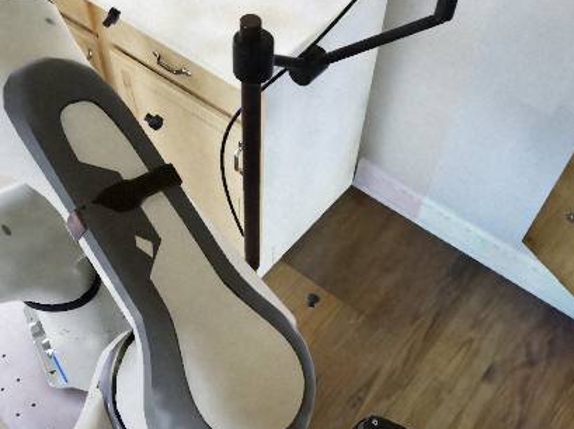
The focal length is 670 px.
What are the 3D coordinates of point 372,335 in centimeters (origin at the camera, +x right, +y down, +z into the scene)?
(27.2, 38.5, 208.3)

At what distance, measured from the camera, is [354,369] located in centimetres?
200.9

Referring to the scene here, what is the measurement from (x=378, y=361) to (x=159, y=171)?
1.764 m

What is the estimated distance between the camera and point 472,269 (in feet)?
7.396

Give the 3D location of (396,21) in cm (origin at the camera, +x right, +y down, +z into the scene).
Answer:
(31.0, -54.2, 192.2)

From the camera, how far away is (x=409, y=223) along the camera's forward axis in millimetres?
2364

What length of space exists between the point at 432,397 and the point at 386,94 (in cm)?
94.7

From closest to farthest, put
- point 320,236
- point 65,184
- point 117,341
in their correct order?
point 65,184 → point 117,341 → point 320,236

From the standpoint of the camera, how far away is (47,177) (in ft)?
1.163

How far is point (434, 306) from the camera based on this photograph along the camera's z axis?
215.9 cm

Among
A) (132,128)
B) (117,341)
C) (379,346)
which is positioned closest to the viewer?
(132,128)

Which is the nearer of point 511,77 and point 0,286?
point 0,286

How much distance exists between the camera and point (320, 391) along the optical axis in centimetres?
196.0

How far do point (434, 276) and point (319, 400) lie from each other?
0.600 m

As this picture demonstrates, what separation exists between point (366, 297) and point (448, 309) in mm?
268

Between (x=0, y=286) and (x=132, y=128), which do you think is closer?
(x=132, y=128)

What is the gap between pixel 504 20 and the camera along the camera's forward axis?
170.4cm

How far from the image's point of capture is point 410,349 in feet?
6.754

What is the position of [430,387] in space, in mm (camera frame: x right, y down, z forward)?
(435, 526, 1983)

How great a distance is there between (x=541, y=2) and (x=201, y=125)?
0.884 meters

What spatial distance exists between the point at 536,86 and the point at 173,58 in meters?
0.934

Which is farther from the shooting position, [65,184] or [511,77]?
[511,77]

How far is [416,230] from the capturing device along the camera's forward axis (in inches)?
92.36
